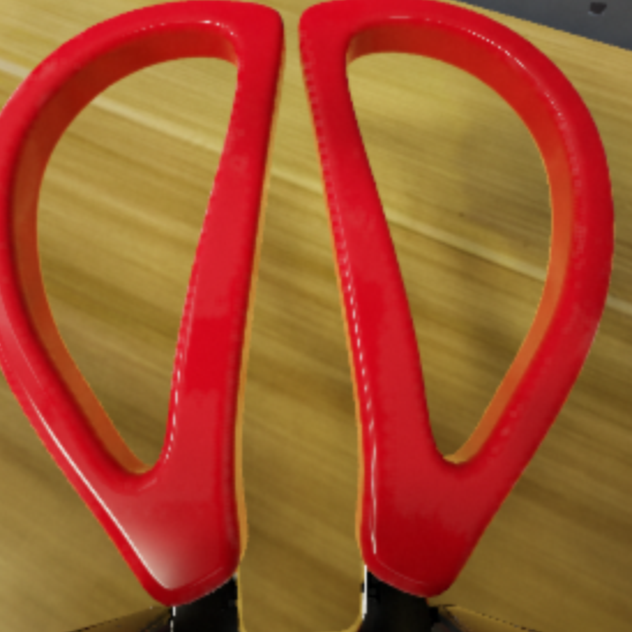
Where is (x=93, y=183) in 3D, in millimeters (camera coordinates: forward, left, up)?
(144, 65, 42)

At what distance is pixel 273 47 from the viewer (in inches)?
2.76

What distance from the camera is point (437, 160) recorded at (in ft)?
0.484

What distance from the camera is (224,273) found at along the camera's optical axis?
2.61 inches

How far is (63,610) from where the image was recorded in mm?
117

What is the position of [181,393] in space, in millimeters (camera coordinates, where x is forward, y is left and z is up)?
(65, 16, -7)

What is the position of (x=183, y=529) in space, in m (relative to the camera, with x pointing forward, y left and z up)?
(0.063, 0.014, -0.021)

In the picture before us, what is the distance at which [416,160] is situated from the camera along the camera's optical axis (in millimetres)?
147

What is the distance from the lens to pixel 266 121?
6.9 cm

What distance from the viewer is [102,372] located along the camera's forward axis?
129 mm

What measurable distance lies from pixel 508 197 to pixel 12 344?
128 mm

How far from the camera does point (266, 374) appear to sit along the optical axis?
0.129 meters

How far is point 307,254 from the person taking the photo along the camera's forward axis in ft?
0.454
